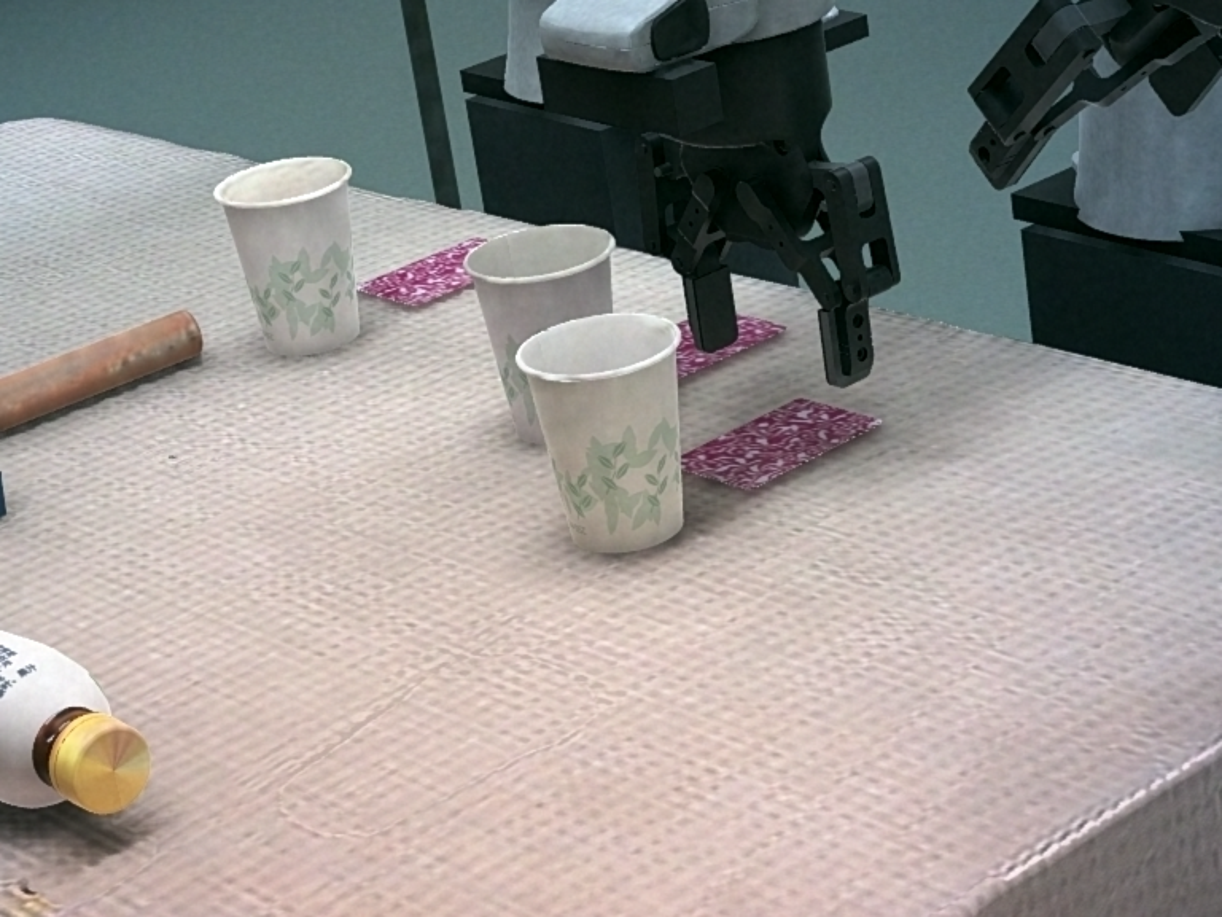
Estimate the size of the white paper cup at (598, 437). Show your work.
Actual size: about 10.6 cm
Edge pixels: (597, 315), (600, 552)
Size in pixels = sqrt((600 - 597)^2 + (552 - 315)^2) = 237 px
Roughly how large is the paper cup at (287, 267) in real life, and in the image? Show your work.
Actual size: about 10.6 cm
Edge pixels: (282, 161), (292, 356)
Size in pixels = sqrt((292 - 282)^2 + (356 - 161)^2) = 195 px
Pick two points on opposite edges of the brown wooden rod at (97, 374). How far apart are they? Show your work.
Actual size: about 2.5 cm
Edge pixels: (87, 345), (104, 391)
Size in pixels = sqrt((104 - 87)^2 + (391 - 345)^2) = 49 px
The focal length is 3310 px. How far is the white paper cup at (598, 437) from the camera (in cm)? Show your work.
Depth = focal length * actual size / size in pixels = 3310 * 10.6 / 237 = 148.0 cm
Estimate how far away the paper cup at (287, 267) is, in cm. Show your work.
Depth = focal length * actual size / size in pixels = 3310 * 10.6 / 195 = 179.9 cm
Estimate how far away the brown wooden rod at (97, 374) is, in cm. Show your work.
Depth = focal length * actual size / size in pixels = 3310 * 2.5 / 49 = 168.9 cm
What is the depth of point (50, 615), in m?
1.476
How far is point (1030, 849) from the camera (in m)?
1.166
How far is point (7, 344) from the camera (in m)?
1.819
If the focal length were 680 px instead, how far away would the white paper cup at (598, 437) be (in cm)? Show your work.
Depth = focal length * actual size / size in pixels = 680 * 10.6 / 237 = 30.4 cm
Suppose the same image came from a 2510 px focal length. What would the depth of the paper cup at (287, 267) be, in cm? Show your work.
Depth = focal length * actual size / size in pixels = 2510 * 10.6 / 195 = 136.4 cm
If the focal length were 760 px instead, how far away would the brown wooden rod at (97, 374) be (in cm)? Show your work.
Depth = focal length * actual size / size in pixels = 760 * 2.5 / 49 = 38.8 cm
